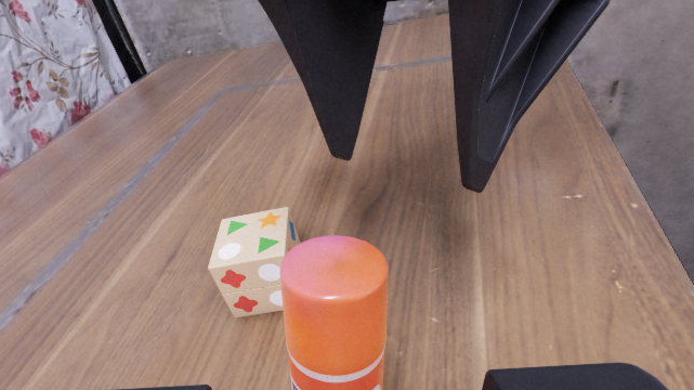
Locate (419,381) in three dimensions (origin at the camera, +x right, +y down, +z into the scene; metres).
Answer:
(0.038, 0.098, 0.222)

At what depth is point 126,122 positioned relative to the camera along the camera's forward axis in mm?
641

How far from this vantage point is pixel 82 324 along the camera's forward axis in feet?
0.98

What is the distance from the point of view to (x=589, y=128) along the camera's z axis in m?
0.39

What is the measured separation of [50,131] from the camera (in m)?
0.66

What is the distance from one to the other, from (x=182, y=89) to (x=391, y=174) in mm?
503

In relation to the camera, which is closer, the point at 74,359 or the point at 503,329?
the point at 503,329

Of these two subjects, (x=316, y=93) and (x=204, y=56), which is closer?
(x=316, y=93)

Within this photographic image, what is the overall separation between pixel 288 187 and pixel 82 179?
295 millimetres

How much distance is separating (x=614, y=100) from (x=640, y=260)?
0.66 metres

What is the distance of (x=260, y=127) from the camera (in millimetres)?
526

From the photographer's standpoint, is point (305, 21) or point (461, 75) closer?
point (461, 75)

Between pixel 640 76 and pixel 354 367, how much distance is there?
0.87 metres

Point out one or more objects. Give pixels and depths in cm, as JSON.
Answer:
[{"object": "orange glue stick cap", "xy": [339, 306], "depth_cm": 9.3}]

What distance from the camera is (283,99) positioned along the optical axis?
58.9 centimetres

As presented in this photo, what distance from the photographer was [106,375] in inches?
10.17

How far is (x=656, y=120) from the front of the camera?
2.654 feet

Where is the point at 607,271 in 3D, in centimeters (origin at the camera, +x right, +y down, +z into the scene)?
(15.4, 4.5, 25.8)
